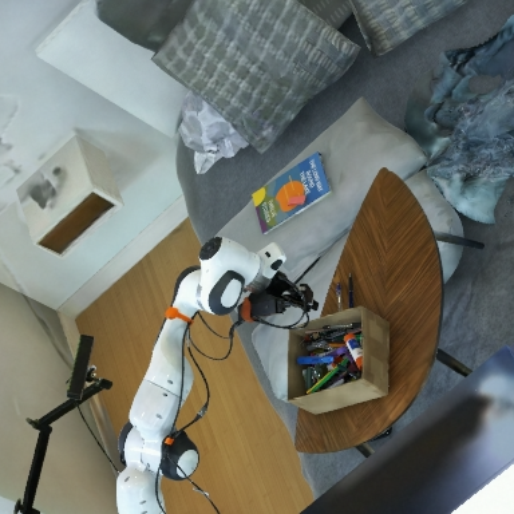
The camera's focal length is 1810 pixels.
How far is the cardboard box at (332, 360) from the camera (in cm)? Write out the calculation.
True size ≈ 26.2 cm
Endpoints: (287, 360), (389, 360)
Apparent size = 389 − 287 = 102 px
Depth = focal length × true size / apparent size = 1810 × 26.2 / 102 = 464.9 cm
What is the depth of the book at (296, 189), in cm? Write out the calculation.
True size ≈ 23.9 cm
Endpoints: (257, 213), (325, 172)
Apparent size = √((325 − 257)² + (213 − 172)²) = 79 px
Depth = focal length × true size / apparent size = 1810 × 23.9 / 79 = 547.6 cm
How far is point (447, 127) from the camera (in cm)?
516.9
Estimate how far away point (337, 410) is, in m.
4.449
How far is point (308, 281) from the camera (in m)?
5.099
